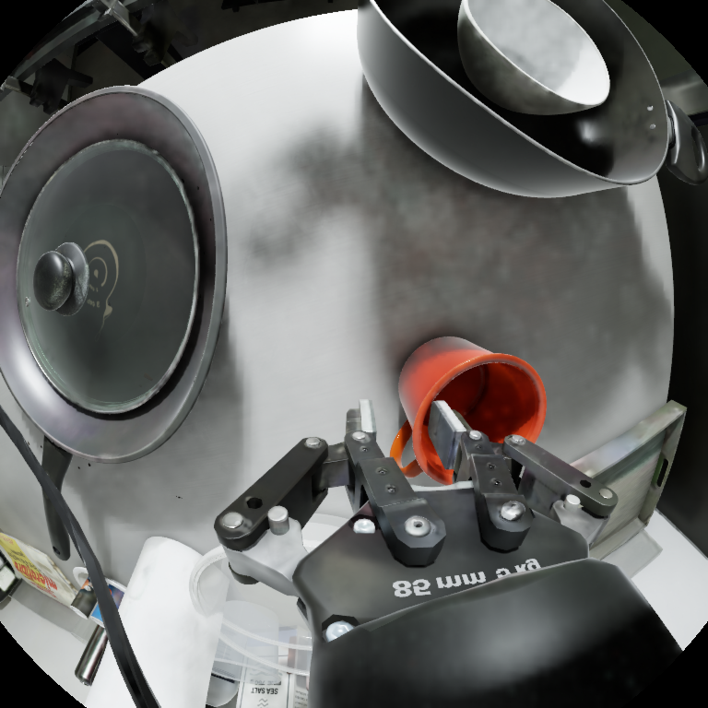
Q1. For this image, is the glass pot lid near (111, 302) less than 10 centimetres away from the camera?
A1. no

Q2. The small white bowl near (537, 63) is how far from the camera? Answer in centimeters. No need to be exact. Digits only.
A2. 15

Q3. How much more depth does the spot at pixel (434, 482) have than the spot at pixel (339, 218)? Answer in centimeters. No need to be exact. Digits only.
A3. 6

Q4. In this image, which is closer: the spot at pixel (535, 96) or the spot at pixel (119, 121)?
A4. spot at pixel (535, 96)

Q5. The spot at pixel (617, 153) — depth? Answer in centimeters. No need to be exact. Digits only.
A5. 15

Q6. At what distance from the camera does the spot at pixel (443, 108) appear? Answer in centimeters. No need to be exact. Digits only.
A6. 12

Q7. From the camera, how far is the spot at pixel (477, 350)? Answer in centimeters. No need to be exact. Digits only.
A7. 18

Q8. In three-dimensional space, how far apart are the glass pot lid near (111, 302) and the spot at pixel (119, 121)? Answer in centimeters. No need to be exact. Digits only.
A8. 16

